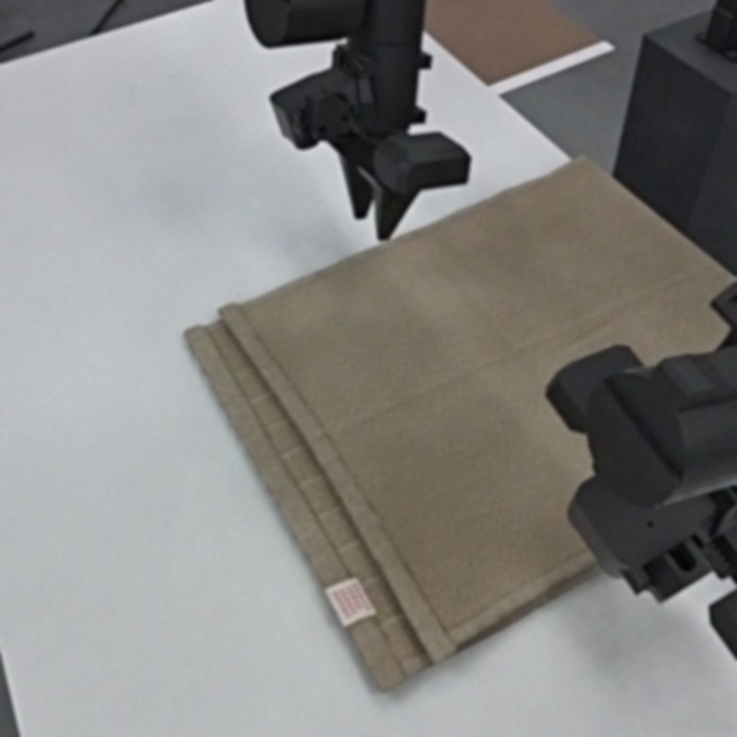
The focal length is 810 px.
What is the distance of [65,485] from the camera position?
585 mm

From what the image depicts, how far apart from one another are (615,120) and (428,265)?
163.1 cm

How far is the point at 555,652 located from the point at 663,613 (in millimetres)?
73

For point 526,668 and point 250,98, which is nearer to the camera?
point 526,668

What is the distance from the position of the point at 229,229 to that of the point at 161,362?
160mm

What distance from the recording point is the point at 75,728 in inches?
18.87

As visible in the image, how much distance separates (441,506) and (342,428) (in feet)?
0.31

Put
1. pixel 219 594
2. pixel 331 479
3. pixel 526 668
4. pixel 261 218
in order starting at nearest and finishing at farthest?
1. pixel 526 668
2. pixel 219 594
3. pixel 331 479
4. pixel 261 218

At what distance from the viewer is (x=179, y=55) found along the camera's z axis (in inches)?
37.08

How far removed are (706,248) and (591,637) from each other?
69.6cm

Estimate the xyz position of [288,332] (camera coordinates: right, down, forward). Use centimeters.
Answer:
(-6.4, -2.9, 65.3)

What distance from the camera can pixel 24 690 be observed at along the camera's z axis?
495 mm

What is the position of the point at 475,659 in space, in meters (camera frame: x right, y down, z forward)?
(0.064, 0.176, 0.492)

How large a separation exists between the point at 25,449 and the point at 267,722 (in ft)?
0.91

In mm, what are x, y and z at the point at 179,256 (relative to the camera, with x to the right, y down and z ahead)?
(-170, -101, 729)

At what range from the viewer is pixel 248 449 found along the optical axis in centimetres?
58.7

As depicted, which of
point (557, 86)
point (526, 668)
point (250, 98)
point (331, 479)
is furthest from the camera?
point (557, 86)

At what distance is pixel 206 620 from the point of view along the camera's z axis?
51.6cm

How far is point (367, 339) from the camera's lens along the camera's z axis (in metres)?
0.64

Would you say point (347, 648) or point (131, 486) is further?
point (131, 486)

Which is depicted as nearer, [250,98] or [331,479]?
[331,479]

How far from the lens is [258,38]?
1.800ft

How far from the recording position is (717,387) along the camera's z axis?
30.9 centimetres
